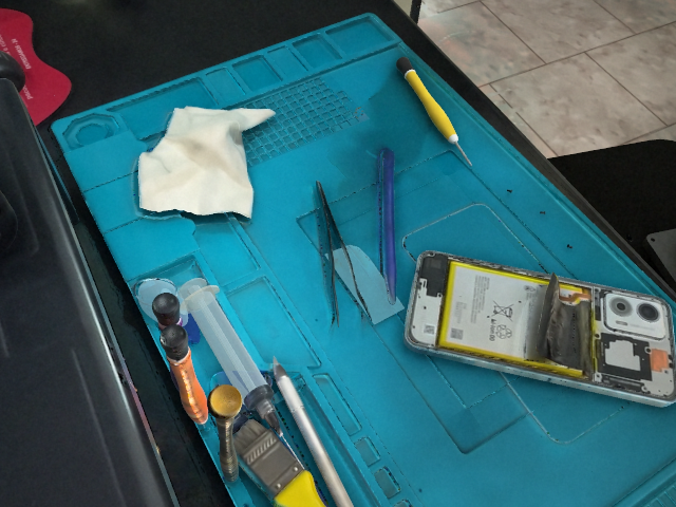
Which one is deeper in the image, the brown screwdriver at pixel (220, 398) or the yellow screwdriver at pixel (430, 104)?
yellow screwdriver
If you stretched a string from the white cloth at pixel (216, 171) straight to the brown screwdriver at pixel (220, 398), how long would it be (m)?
0.232
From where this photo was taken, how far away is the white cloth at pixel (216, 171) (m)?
0.431
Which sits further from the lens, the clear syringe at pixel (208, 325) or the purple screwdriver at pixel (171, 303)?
clear syringe
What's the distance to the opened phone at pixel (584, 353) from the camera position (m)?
0.374
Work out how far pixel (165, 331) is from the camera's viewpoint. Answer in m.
0.236
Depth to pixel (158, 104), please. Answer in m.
0.495
